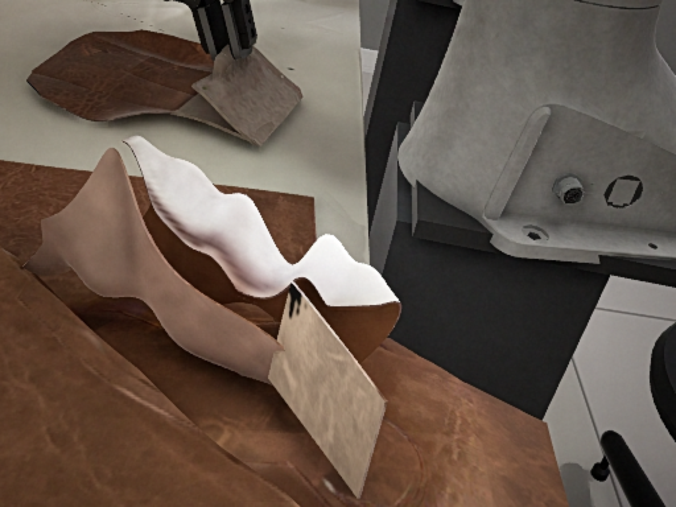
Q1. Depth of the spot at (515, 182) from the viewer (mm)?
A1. 482 millimetres

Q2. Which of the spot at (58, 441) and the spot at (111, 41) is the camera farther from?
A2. the spot at (111, 41)

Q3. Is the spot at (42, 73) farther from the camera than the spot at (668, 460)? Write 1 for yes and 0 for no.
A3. 0

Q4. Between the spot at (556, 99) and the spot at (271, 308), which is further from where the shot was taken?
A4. the spot at (556, 99)

